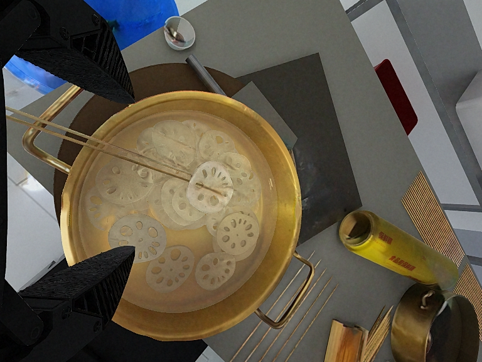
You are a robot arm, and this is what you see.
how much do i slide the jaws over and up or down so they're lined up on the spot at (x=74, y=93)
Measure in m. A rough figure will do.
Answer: left 0.10 m, up 0.08 m
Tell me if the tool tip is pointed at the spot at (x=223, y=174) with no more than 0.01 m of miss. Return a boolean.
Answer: false
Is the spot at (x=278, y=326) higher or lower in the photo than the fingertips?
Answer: lower
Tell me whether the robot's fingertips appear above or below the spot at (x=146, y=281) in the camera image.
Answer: above
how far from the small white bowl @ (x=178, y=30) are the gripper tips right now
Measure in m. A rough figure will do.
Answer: approximately 0.42 m
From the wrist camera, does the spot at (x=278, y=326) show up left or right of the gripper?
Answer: right
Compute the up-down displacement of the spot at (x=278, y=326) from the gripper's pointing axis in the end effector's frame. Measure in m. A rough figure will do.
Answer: down 0.22 m
